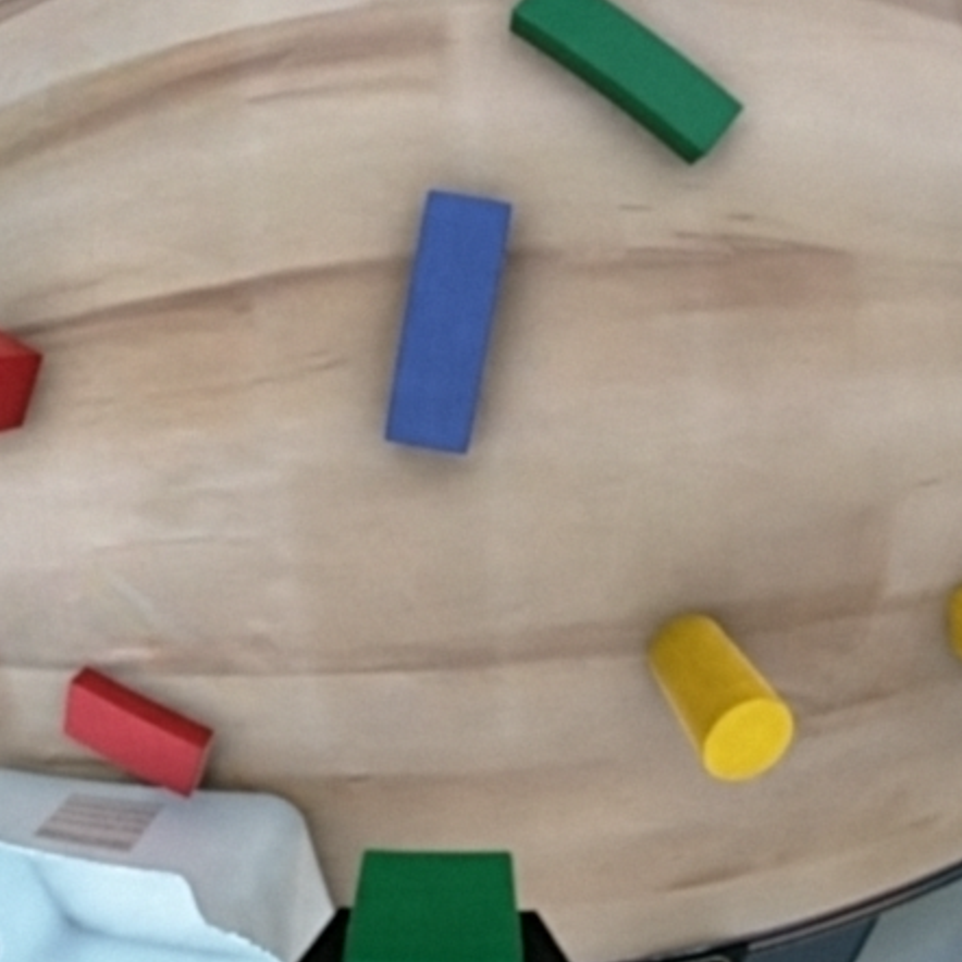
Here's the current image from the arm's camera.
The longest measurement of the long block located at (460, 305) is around 3.0 in.
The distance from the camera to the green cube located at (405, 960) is 3.3 in.
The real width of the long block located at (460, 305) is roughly 1.0 in.
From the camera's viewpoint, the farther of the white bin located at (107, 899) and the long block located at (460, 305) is the white bin.
